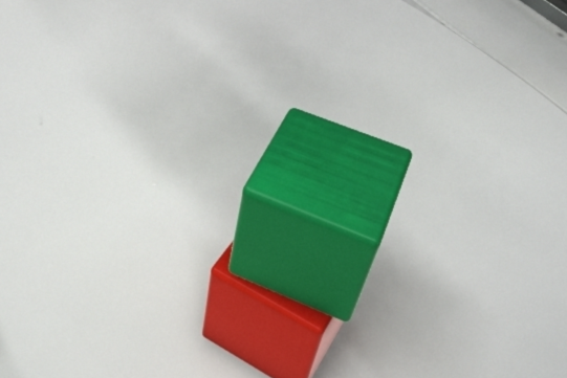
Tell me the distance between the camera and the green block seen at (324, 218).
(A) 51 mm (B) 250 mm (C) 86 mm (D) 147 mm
(B) 250 mm

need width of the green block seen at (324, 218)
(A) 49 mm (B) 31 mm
(A) 49 mm

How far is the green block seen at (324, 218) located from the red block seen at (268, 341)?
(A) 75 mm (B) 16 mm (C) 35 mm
(A) 75 mm

